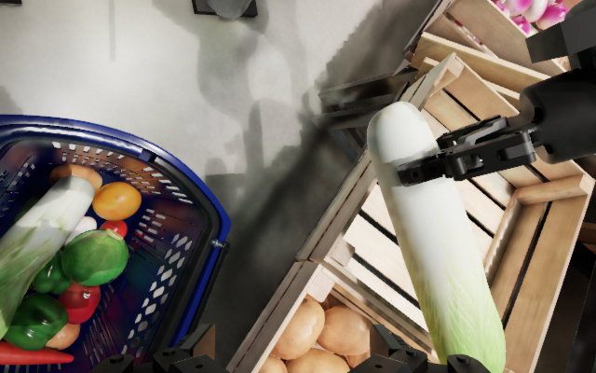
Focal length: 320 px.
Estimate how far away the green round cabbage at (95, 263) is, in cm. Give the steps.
Physical size ≈ 10.1 cm
Opposite edges: (92, 229), (97, 285)
Apparent size = sqrt((97 - 92)^2 + (285 - 229)^2) = 56 px
Depth = focal length * physical size / apparent size = 320 * 10.1 / 56 = 57.7 cm
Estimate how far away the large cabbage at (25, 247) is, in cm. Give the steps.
Physical size ≈ 8.5 cm
Opposite edges: (4, 234), (47, 262)
Apparent size = sqrt((47 - 4)^2 + (262 - 234)^2) = 51 px
Depth = focal length * physical size / apparent size = 320 * 8.5 / 51 = 53.3 cm
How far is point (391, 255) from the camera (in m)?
0.598
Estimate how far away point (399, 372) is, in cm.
10.6
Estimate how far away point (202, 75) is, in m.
0.799
